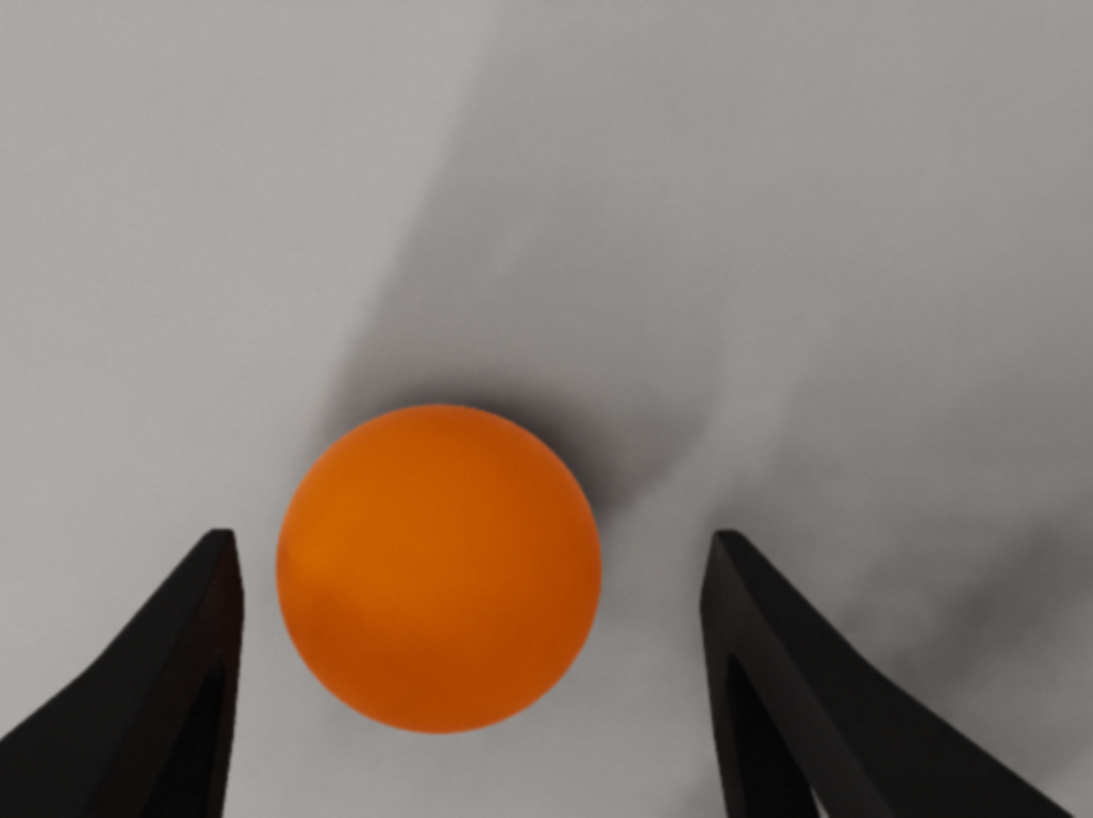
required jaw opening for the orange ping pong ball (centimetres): 3.8
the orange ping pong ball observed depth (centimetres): 12.9
